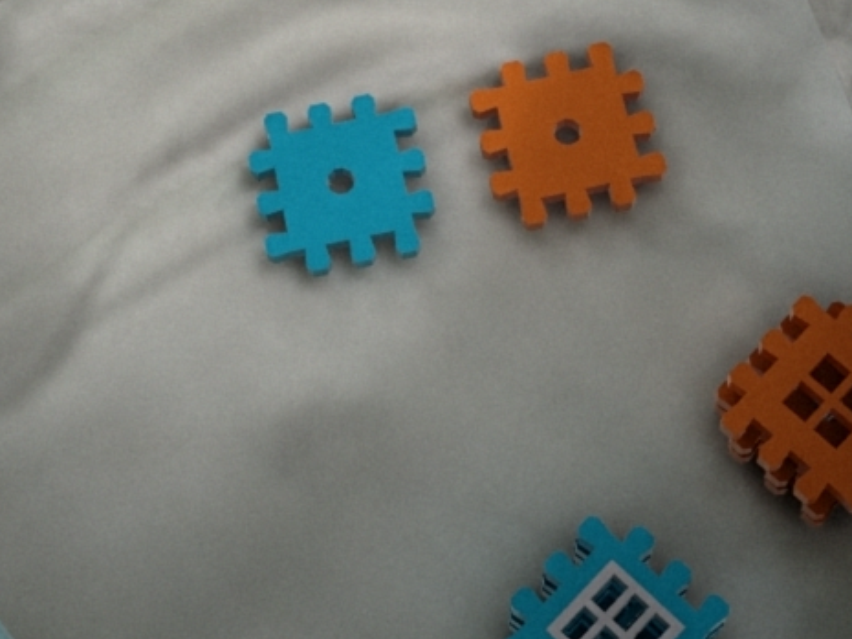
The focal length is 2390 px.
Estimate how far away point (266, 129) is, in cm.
66.9
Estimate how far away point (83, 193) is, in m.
0.67
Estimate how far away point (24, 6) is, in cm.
69.4
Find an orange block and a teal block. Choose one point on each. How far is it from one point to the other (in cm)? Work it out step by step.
Orange block: at (781, 420), depth ≈ 61.9 cm
Teal block: at (323, 151), depth ≈ 66.6 cm
Gap in the image plane ≈ 13.8 cm
Depth gap = 66.6 - 61.9 = 4.7 cm
Total distance = √(gap in the image plane² + depth gap²) = √(13.8² + 4.7²) = 14.6 cm
